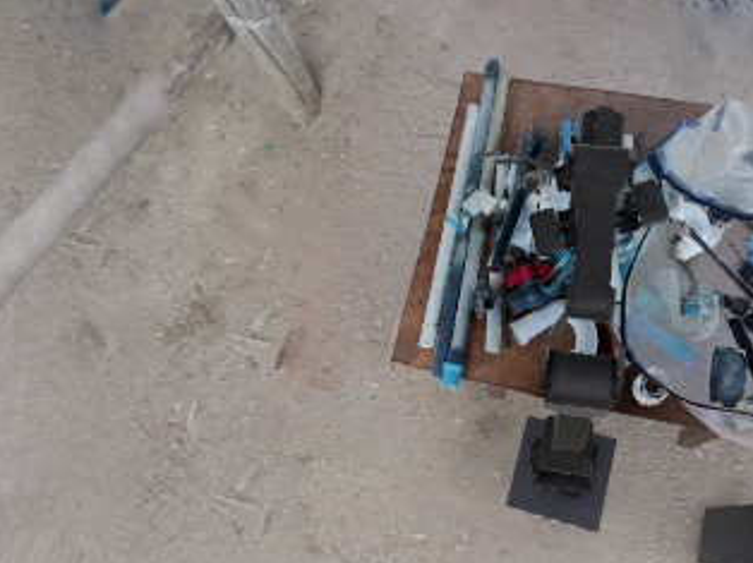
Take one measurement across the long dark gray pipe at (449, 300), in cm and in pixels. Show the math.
True span ≈ 25.4 cm
Endpoints: (436, 378), (462, 232)
Span in pixels = sqrt((462 - 436)^2 + (378 - 232)^2) = 148 px
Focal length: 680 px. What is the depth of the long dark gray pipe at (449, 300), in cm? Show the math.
Depth = focal length * true span / span in pixels = 680 * 25.4 / 148 = 116.7 cm
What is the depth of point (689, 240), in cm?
107.7
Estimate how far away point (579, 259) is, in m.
0.699
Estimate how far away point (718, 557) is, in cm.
153.7
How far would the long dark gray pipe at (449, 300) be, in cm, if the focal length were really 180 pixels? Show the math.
Depth = focal length * true span / span in pixels = 180 * 25.4 / 148 = 30.9 cm
